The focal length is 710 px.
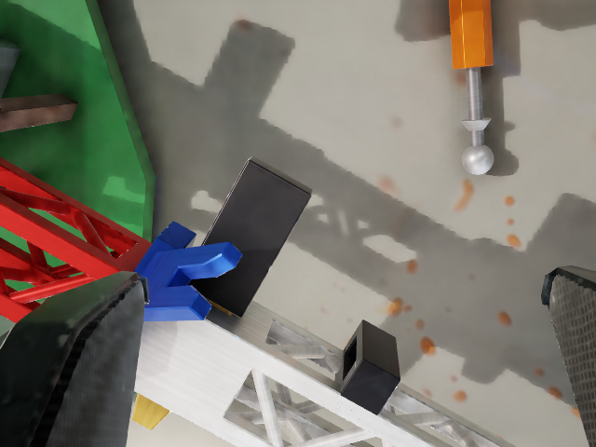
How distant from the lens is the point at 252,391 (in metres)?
0.165

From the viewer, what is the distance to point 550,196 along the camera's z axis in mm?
213

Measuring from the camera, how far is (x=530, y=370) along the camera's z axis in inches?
8.87

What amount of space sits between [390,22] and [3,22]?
114mm

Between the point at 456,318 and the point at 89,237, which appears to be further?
the point at 456,318

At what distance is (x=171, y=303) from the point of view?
126 millimetres

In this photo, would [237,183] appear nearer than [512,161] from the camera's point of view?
Yes

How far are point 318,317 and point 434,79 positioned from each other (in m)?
0.082

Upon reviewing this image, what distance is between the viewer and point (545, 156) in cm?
21.1

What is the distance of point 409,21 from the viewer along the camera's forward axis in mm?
207

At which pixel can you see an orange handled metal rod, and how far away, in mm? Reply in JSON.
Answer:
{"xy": [470, 14], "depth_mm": 194}

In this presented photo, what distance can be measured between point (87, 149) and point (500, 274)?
0.433 ft

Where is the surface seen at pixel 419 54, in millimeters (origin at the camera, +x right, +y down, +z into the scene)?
(36, -49, 208)

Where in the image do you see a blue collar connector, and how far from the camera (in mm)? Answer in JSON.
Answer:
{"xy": [171, 273], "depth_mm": 135}

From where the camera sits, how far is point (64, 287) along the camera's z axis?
14.5 cm

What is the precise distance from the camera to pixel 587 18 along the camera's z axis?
0.201 m

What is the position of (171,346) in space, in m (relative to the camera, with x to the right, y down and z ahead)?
(-0.026, 0.025, 0.145)

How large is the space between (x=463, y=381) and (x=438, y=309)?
26 mm
